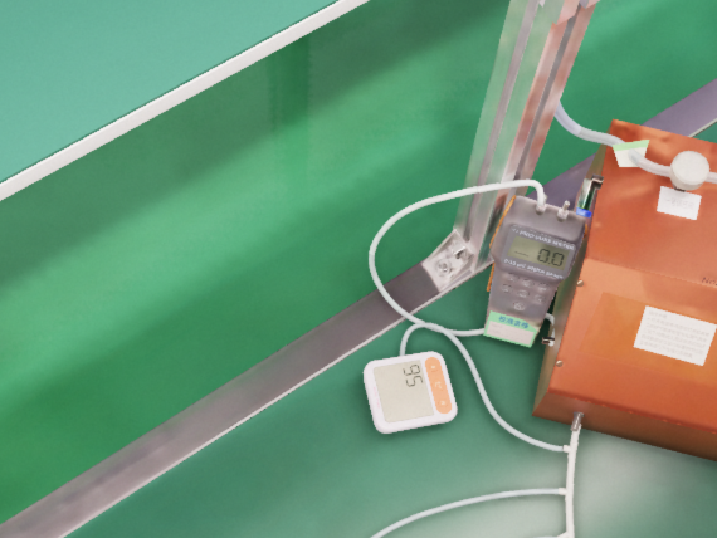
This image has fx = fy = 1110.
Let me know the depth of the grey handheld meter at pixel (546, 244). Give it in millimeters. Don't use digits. nine hundred seventy-one millimetres
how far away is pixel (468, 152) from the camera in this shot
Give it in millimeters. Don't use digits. one thousand one hundred seventy-three millimetres
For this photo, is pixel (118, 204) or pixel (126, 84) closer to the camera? pixel (126, 84)
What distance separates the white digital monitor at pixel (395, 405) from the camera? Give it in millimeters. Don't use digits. one thousand twenty-three millimetres
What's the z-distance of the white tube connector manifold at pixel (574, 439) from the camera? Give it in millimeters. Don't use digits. one thousand six millimetres
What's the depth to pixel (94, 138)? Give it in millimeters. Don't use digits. five hundred thirteen millimetres
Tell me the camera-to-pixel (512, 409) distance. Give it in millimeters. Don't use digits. one thousand fifty-six millimetres
